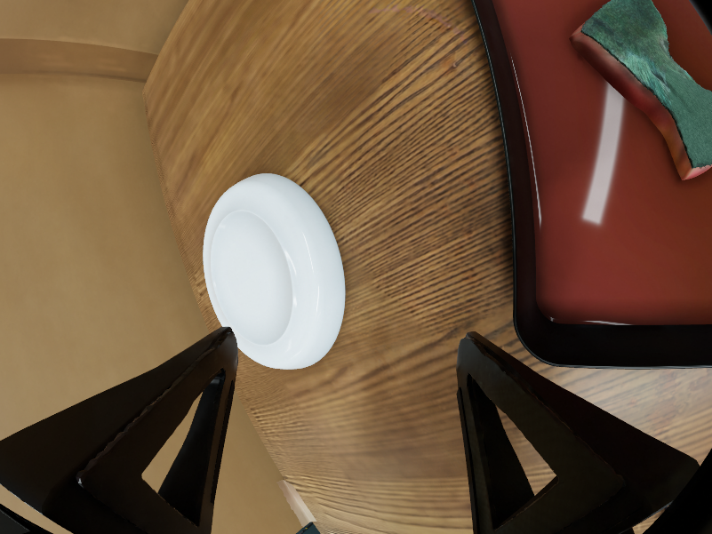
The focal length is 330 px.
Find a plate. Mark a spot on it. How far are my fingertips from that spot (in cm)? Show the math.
Where the fingertips would meet: pixel (346, 349), depth ≈ 9.9 cm
Plate: pixel (294, 300), depth ≈ 24.1 cm
Ahead = object depth - fingertip depth = 24.1 - 9.9 = 14.2 cm
Right of the fingertips ≈ -4.2 cm
Down from the fingertips ≈ 0.1 cm
Distance = √(ahead² + right² + down²) = √(14.2² + (-4.2)² + 0.1²) = 14.8 cm
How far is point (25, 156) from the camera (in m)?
0.26
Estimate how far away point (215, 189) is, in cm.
32.3
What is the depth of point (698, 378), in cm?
10.2
